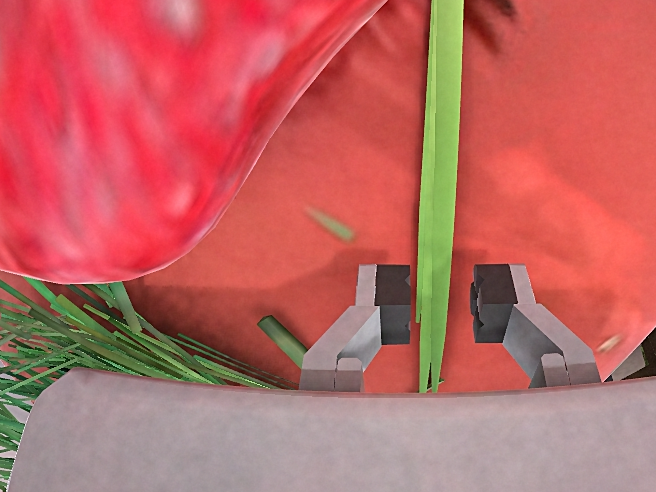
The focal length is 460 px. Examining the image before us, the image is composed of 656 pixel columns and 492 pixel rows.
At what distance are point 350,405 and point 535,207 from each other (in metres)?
0.086

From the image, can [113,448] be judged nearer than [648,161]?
Yes

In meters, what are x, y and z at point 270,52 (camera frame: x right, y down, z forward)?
(-0.009, -0.029, 0.065)

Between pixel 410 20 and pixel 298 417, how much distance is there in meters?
0.090

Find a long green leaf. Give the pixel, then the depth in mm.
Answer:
(442,106), 108 mm

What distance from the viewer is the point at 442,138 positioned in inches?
4.50

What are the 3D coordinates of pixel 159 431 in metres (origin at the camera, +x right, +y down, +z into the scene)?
(-0.036, 0.038, 0.086)

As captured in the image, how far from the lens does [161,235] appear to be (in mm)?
69

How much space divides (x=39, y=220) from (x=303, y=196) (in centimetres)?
8.9

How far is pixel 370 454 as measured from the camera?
0.259ft

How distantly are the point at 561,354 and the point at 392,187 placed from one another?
67mm

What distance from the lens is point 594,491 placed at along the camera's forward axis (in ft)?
0.215

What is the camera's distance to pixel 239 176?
0.079 metres

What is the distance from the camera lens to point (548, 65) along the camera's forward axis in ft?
0.328

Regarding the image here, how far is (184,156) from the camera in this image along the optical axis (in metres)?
0.064

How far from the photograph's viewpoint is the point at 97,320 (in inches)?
7.88

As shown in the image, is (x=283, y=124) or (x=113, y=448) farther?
(x=283, y=124)

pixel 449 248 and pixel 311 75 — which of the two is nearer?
pixel 311 75
